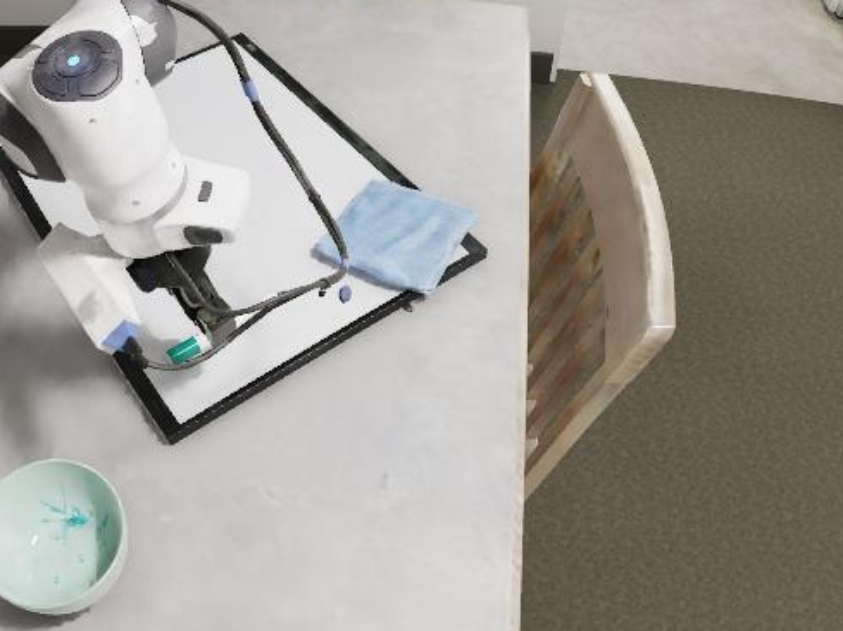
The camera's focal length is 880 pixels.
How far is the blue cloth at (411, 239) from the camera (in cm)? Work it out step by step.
True size ≈ 14.5 cm
Edge pixels: (341, 213), (453, 255)
Size in pixels = √((453 - 341)² + (255 - 213)²) = 120 px
Distance = focal length × true size / size in pixels = 880 × 14.5 / 120 = 106.3 cm
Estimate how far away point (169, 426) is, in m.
0.846
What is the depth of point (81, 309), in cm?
65.6
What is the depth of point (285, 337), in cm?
93.6
